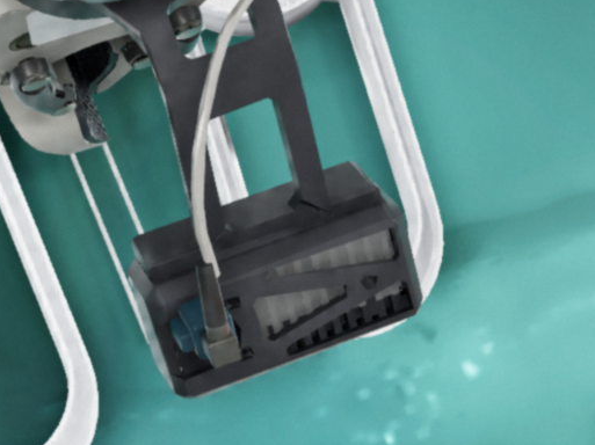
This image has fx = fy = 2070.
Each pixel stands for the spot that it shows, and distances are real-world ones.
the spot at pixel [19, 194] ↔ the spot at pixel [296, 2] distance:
10.4 cm
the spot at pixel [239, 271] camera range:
50.2 cm
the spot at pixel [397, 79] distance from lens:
63.9 cm
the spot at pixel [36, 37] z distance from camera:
53.5 cm
